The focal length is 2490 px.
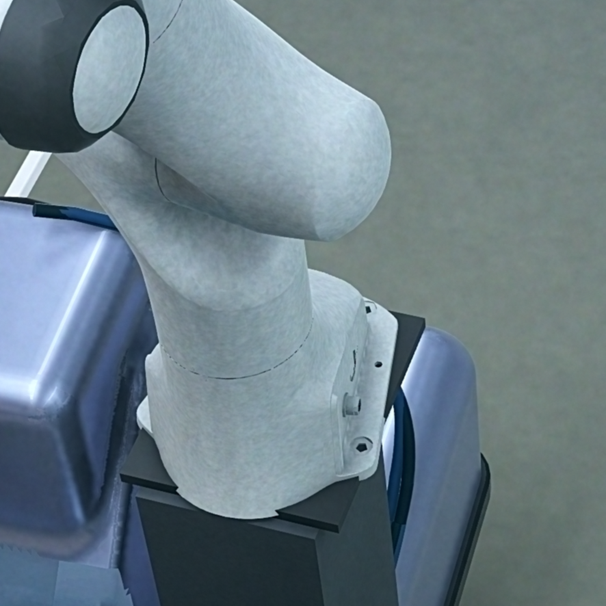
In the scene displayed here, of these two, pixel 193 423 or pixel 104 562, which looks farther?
pixel 104 562

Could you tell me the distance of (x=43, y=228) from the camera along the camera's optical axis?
1.970 meters

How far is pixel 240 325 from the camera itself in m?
1.664

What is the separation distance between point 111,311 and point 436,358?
48.6cm

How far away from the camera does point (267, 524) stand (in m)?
1.800

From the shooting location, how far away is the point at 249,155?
1.503 m

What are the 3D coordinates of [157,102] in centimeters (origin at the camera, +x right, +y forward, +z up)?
(-8.4, 144.7, 11.6)

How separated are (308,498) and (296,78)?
398 millimetres

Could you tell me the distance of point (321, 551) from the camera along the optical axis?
5.948 feet

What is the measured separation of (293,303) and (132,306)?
1.049ft

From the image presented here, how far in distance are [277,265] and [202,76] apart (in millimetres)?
234

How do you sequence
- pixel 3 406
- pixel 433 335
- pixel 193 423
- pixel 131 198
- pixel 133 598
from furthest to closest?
pixel 433 335 > pixel 133 598 > pixel 3 406 > pixel 193 423 > pixel 131 198

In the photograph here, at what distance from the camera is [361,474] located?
5.936ft

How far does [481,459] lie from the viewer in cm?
251.7

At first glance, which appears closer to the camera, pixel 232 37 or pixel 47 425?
pixel 232 37

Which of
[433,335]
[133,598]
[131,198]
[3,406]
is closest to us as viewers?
[131,198]

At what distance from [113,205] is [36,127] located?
1.245 feet

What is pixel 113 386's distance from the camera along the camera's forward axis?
195.9cm

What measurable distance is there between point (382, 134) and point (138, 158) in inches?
6.07

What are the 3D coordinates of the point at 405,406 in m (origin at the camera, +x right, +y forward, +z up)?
(0.084, 2.032, -0.084)

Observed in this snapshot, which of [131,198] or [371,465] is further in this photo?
[371,465]

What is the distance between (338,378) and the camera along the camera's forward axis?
1.783m

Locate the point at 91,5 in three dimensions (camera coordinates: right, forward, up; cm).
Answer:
(-10.4, 122.8, 14.6)
